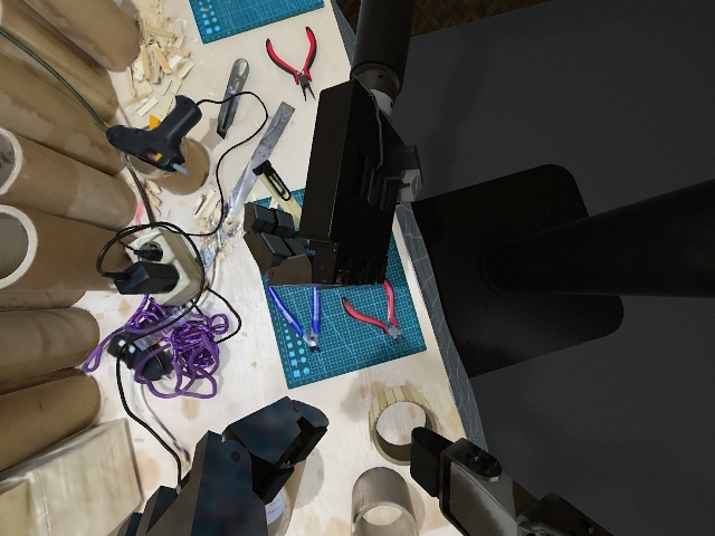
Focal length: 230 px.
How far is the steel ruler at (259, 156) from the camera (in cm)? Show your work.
Physical size ≈ 21.8 cm
Opposite edges: (226, 217), (288, 105)
Size in the image = sqrt((288 - 226)^2 + (217 - 105)^2) = 128 px
Distance from the camera = focal length * physical size / size in the image = 230 * 21.8 / 128 = 39.2 cm
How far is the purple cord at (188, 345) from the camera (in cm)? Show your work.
Physical size ≈ 7.6 cm
Opposite edges: (175, 321), (201, 368)
Size in the image = sqrt((201 - 175)^2 + (368 - 321)^2) = 54 px
Distance from the camera = focal length * physical size / size in the image = 230 * 7.6 / 54 = 32.4 cm
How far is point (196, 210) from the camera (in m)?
0.382
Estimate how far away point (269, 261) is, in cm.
21.6
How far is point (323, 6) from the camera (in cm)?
41.6
